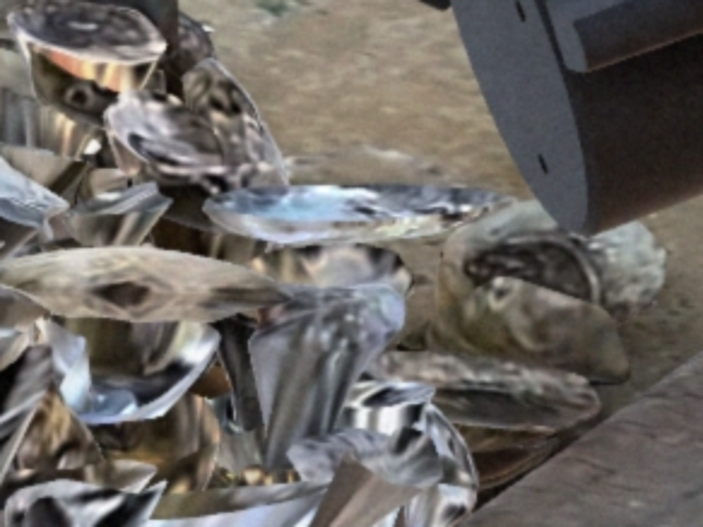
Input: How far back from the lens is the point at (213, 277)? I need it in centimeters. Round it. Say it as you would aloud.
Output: Ninety-one centimetres
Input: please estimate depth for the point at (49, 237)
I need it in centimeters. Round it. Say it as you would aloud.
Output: One hundred three centimetres
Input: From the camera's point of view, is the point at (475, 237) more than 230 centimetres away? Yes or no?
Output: No
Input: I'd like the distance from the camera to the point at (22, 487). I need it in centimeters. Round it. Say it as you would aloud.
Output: Ninety centimetres
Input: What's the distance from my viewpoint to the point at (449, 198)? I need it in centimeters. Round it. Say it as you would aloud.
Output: One hundred four centimetres
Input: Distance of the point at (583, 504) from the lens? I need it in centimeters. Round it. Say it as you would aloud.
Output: Ninety-six centimetres
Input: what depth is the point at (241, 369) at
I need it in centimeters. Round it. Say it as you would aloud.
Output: Ninety-five centimetres
